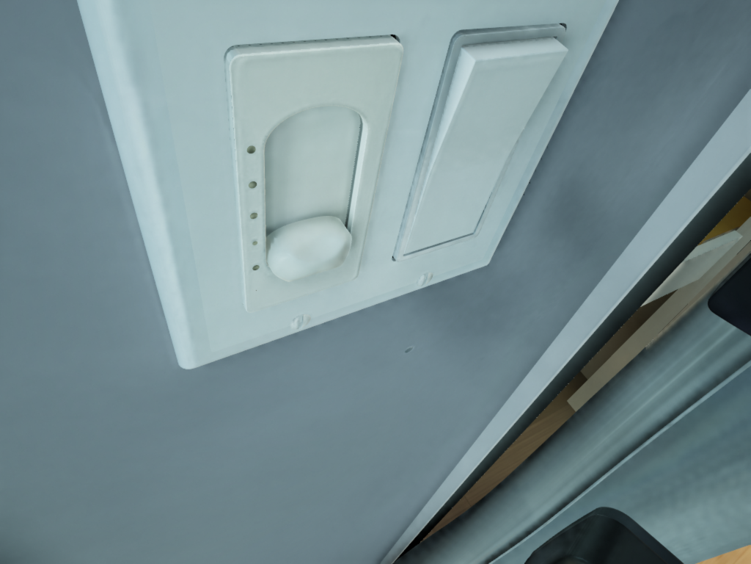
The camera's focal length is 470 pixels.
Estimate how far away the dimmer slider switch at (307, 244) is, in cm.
11.3
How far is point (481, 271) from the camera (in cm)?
19.4
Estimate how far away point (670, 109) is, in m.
0.177
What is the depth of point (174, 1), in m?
0.067
